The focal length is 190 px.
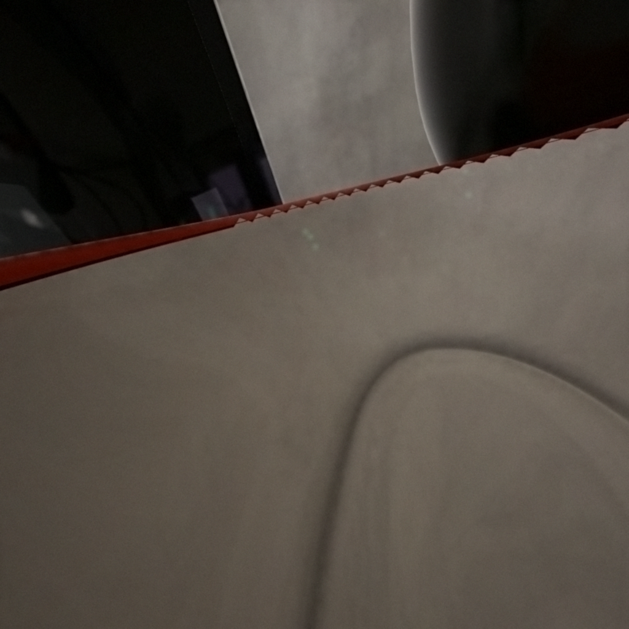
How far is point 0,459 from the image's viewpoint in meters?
0.026

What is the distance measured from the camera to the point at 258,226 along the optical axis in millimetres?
72

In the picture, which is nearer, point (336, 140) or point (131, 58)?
point (131, 58)

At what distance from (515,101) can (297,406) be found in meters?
0.178

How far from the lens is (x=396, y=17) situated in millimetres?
236

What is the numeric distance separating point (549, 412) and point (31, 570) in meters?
0.119

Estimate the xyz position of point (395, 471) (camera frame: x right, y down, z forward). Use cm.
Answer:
(2.8, 5.3, 6.4)

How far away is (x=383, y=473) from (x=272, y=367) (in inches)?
2.05

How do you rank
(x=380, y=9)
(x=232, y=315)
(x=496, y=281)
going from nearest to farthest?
(x=232, y=315)
(x=496, y=281)
(x=380, y=9)

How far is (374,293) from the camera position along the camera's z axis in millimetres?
102

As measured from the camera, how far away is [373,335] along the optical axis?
0.106 metres

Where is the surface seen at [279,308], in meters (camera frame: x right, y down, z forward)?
(-0.014, -0.003, 0.076)

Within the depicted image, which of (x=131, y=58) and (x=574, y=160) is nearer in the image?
(x=574, y=160)

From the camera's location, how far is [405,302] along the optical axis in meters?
0.105

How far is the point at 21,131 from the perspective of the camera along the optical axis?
0.102m

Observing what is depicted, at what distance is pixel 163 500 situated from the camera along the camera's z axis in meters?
0.036

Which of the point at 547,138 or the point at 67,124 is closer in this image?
the point at 547,138

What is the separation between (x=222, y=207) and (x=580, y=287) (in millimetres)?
179

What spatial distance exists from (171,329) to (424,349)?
0.381 feet

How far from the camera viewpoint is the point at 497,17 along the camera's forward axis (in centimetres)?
8.2

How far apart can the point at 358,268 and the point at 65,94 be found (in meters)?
0.175

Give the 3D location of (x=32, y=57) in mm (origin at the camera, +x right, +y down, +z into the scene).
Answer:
(-136, -124, 90)

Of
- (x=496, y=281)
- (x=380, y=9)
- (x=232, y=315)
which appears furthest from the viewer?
(x=380, y=9)
